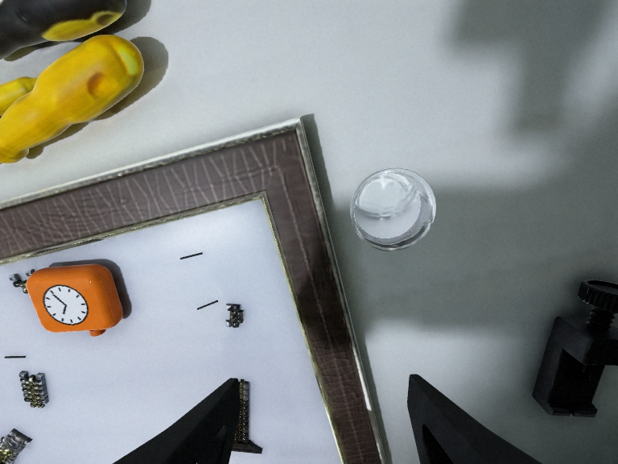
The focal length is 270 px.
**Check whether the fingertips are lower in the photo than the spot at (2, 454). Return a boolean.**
false

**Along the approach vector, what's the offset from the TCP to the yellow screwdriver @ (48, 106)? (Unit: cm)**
3 centimetres

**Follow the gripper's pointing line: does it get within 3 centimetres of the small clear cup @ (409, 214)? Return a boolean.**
false

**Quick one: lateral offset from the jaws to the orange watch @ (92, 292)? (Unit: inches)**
4 inches to the left

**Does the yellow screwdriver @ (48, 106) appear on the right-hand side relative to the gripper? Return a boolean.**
false

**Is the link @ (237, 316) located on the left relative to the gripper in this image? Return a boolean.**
true

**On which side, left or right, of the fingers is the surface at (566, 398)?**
right

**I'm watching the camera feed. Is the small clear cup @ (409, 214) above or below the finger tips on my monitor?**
above

